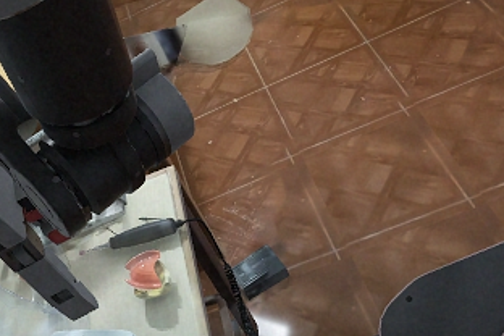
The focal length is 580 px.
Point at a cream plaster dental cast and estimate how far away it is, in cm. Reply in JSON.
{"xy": [162, 270], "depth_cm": 84.6}
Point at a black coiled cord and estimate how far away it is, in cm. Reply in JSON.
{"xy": [244, 317], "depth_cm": 95.2}
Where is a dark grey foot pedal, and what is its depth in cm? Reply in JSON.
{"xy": [264, 275], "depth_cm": 150.3}
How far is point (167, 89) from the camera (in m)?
0.455
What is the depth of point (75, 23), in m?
0.337
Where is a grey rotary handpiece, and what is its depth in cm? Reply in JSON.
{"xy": [165, 226], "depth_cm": 89.5}
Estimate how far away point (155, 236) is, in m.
0.901
